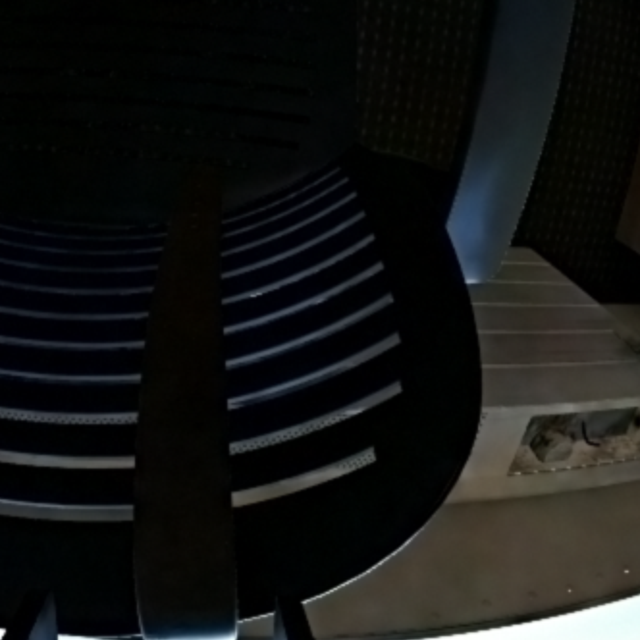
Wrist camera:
Query: Which has the larger depth value, the belt at pixel x=184, y=561 or the black chair at pixel x=373, y=201?
Result: the black chair
Query: Need depth of pixel x=498, y=130 from the camera.
Result: 0.322 m
Query: Compute the norm of the vector from the belt at pixel x=184, y=561 to the black chair at pixel x=373, y=201.
Result: 0.233 m
